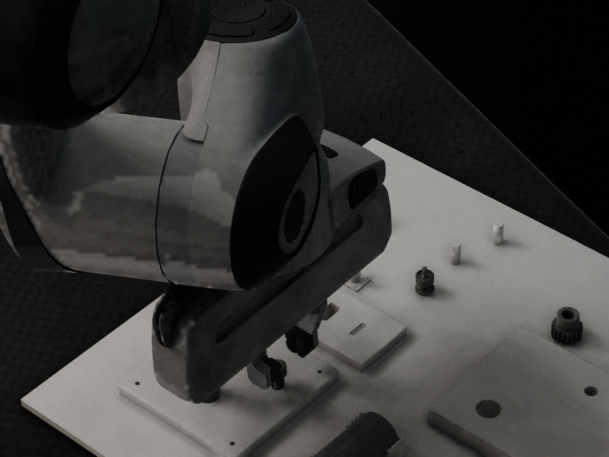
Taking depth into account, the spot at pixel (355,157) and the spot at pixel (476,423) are 0.20 meters apart.
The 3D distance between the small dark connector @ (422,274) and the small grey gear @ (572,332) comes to 0.12 meters.
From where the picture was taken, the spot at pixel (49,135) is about 1.13 meters away.
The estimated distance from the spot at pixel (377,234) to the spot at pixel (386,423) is 0.13 meters.
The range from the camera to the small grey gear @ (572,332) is 1.44 meters.
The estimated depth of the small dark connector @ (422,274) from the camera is 1.49 meters.
